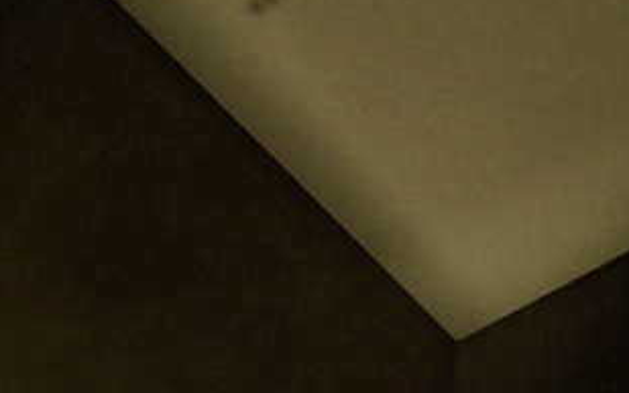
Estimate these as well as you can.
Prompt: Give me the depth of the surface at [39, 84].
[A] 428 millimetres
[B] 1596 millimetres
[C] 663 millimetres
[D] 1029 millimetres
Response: A

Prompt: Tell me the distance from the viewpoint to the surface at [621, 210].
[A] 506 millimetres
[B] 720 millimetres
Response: A

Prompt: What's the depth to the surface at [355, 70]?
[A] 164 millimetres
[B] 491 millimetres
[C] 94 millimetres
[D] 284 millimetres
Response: B

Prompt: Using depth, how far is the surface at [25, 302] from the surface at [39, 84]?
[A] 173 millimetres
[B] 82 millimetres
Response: B

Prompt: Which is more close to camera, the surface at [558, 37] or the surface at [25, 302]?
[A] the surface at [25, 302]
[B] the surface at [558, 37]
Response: A

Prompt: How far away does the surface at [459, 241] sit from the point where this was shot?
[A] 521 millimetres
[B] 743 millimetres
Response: A

